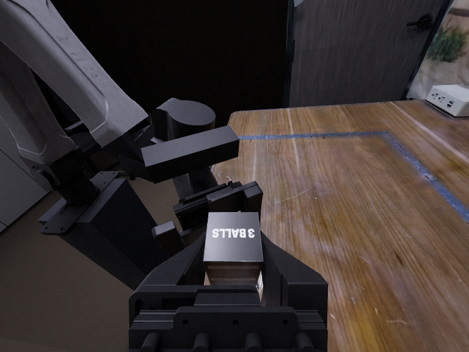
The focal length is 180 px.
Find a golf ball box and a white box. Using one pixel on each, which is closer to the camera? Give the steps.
Golf ball box: pixel (242, 263), depth ≈ 13.3 cm
White box: pixel (438, 96), depth ≈ 56.7 cm
Depths: 13.3 < 56.7
Answer: golf ball box
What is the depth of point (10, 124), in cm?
29.4
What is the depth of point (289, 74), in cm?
172.9
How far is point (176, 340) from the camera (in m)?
0.074
